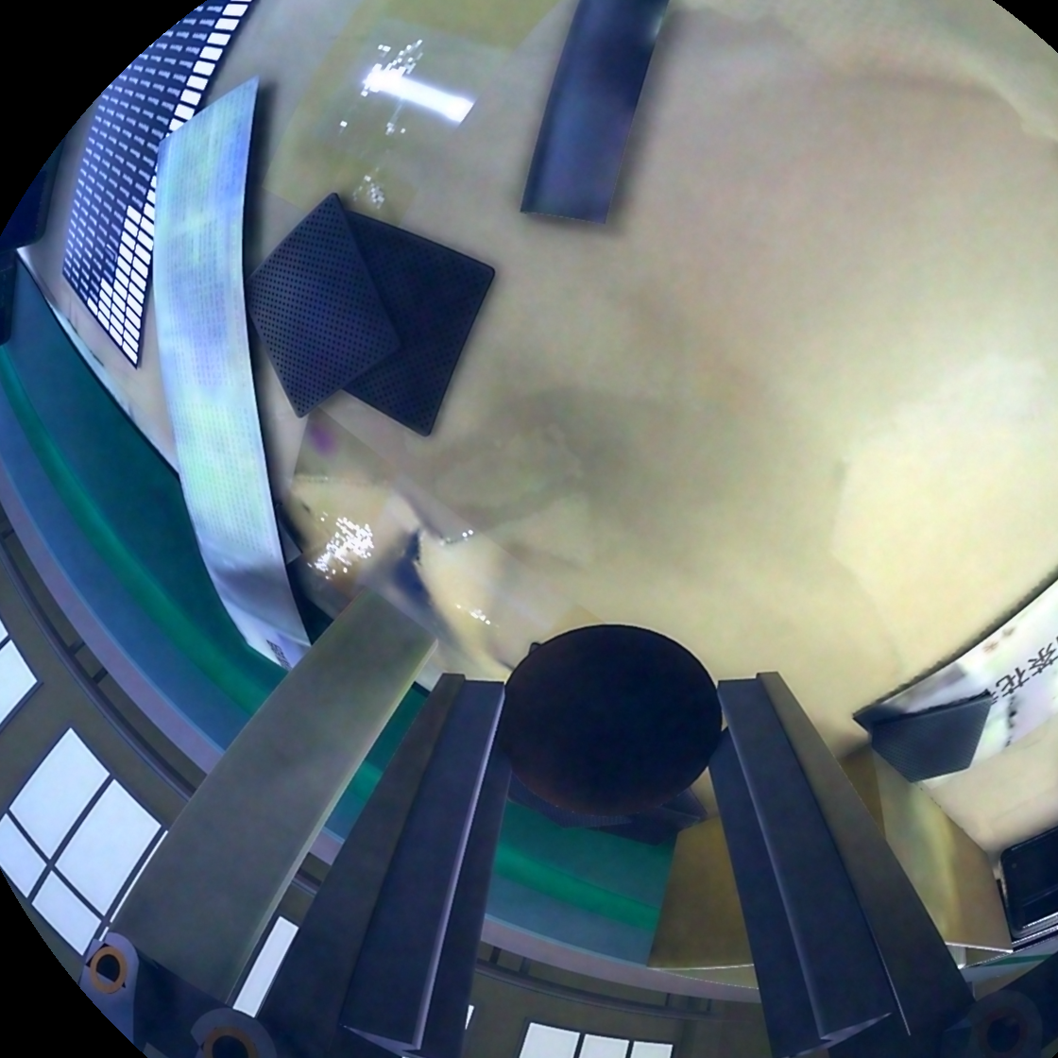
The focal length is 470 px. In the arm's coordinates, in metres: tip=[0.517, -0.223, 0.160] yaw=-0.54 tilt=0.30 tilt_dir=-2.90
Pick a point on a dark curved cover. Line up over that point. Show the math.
Dark curved cover: pixel (617, 36)
Spot straight below the gripper: (651, 549)
Offset right in the picture ≈ -0.009 m
Offset up in the picture ≈ 0.137 m
Picture right, in the arm's axes = (cos(yaw), sin(yaw)) = (cos(-0.54), sin(-0.54)) = (0.858, -0.514)
Picture up, in the arm's axes = (-sin(yaw), cos(yaw)) = (0.514, 0.858)
Move = offset right × picture right + offset up × picture up = -0.009 × (0.858, -0.514) + 0.137 × (0.514, 0.858) = (0.063, 0.122) m
Target = tip + move = (0.517, -0.223) + (0.063, 0.122) = (0.580, -0.101) m
Distance to move = √(0.063² + 0.122²) = 0.137 m
Lined up to begin with (within 0.02 m)? 0.137 ≥ 0.02, so no
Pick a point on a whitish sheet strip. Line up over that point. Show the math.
Whitish sheet strip: pixel (212, 443)
Spot straight below the gripper: (651, 549)
Offset right in the picture ≈ -0.178 m
Offset up in the picture ≈ 0.033 m
Picture right, in the arm's axes = (cos(yaw), sin(yaw)) = (cos(-0.54), sin(-0.54)) = (0.858, -0.514)
Picture up, in the arm's axes = (-sin(yaw), cos(yaw)) = (0.514, 0.858)
Move = offset right × picture right + offset up × picture up = -0.178 × (0.858, -0.514) + 0.033 × (0.514, 0.858) = (-0.136, 0.120) m
Target = tip + move = (0.517, -0.223) + (-0.136, 0.120) = (0.381, -0.103) m
Distance to move = √((-0.136)² + 0.120²) = 0.181 m
Lined up to begin with (within 0.02 m)? 0.181 ≥ 0.02, so no
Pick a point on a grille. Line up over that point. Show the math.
Grille: pixel (914, 759)
Spot straight below the gripper: (651, 549)
Offset right in the picture ≈ 0.125 m
Offset up in the picture ≈ -0.088 m
Picture right, in the arm's axes = (cos(yaw), sin(yaw)) = (cos(-0.54), sin(-0.54)) = (0.858, -0.514)
Picture up, in the arm's axes = (-sin(yaw), cos(yaw)) = (0.514, 0.858)
Move = offset right × picture right + offset up × picture up = 0.125 × (0.858, -0.514) + (-0.088) × (0.514, 0.858) = (0.062, -0.140) m
Target = tip + move = (0.517, -0.223) + (0.062, -0.140) = (0.579, -0.363) m
Distance to move = √(0.062² + (-0.140)²) = 0.153 m
Lined up to begin with (within 0.02 m)? 0.153 ≥ 0.02, so no
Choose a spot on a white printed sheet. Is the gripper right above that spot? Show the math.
White printed sheet: pixel (1041, 656)
Spot straight below the gripper: (651, 549)
Offset right in the picture ≈ 0.158 m
Offset up in the picture ≈ -0.026 m
Picture right, in the arm's axes = (cos(yaw), sin(yaw)) = (cos(-0.54), sin(-0.54)) = (0.858, -0.514)
Picture up, in the arm's axes = (-sin(yaw), cos(yaw)) = (0.514, 0.858)
Move = offset right × picture right + offset up × picture up = 0.158 × (0.858, -0.514) + (-0.026) × (0.514, 0.858) = (0.122, -0.104) m
Target = tip + move = (0.517, -0.223) + (0.122, -0.104) = (0.639, -0.327) m
Distance to move = √(0.122² + (-0.104)²) = 0.160 m
Lined up (within 0.02 m)? 0.160 ≥ 0.02, so no
